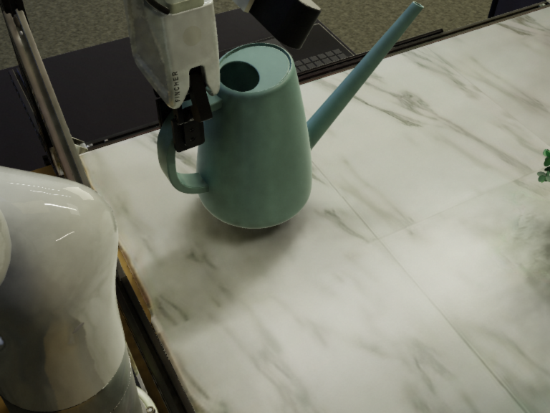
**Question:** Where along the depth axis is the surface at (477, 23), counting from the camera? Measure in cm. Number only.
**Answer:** 111.7

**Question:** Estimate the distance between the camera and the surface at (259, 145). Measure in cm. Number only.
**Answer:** 67.4

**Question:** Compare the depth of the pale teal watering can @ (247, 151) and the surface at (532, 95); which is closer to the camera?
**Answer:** pale teal watering can @ (247, 151)

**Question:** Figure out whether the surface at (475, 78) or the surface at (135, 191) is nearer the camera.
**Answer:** surface at (135, 191)

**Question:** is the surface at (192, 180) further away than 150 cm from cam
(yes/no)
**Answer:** No

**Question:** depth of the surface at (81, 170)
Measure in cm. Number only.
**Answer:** 69.7

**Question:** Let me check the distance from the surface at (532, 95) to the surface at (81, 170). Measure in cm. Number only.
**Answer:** 66.7

